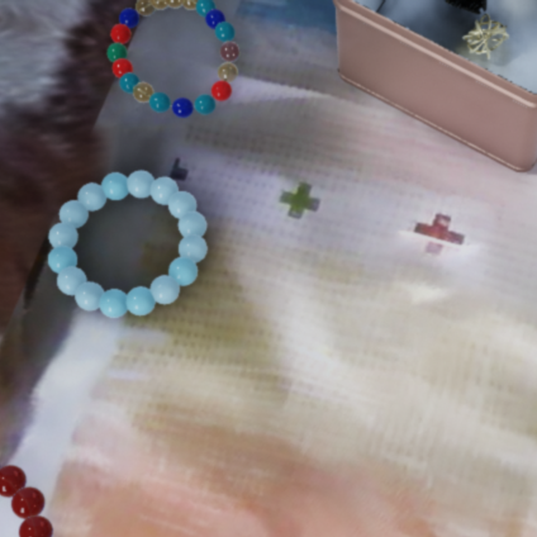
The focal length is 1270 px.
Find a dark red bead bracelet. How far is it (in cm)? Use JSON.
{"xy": [31, 536], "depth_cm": 49.7}
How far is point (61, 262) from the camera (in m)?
0.546
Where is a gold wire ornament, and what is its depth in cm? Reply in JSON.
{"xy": [485, 38], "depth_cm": 58.4}
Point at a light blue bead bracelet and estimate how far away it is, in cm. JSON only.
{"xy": [67, 274], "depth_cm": 54.2}
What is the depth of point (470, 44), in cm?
59.9
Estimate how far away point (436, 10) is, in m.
0.606
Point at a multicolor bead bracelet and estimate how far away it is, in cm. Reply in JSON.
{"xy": [226, 31], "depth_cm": 59.1}
